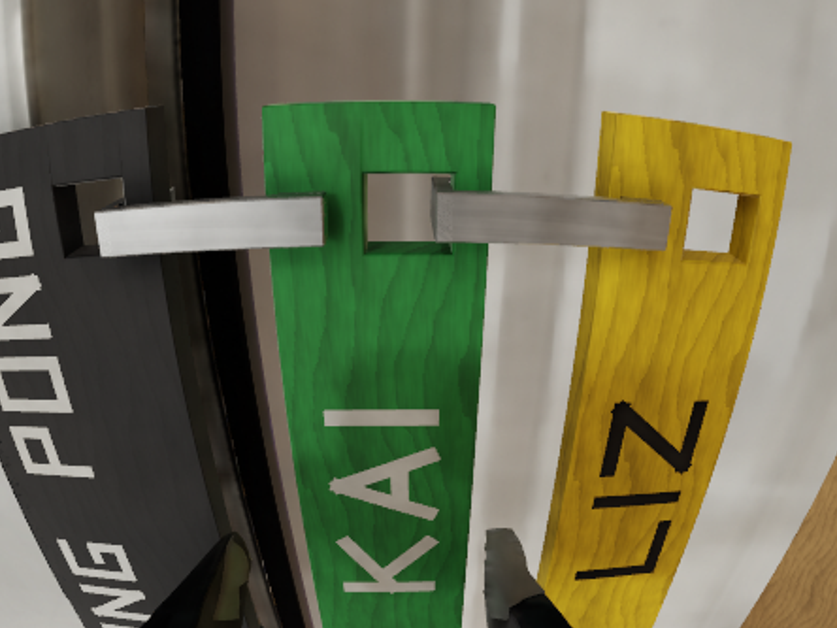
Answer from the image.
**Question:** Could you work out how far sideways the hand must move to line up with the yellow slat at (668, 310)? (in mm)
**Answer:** Right: 58 millimeters.

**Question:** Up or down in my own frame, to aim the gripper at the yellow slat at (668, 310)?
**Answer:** Up.

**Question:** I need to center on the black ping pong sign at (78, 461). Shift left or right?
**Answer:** Left.

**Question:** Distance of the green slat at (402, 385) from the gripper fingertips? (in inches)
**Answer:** Approx. 1.3 inches.

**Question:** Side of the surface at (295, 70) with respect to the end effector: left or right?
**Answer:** Left.

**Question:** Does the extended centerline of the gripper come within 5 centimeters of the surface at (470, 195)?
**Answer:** No.

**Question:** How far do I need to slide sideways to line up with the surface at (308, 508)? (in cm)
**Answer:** Left: 1.2 centimeters.

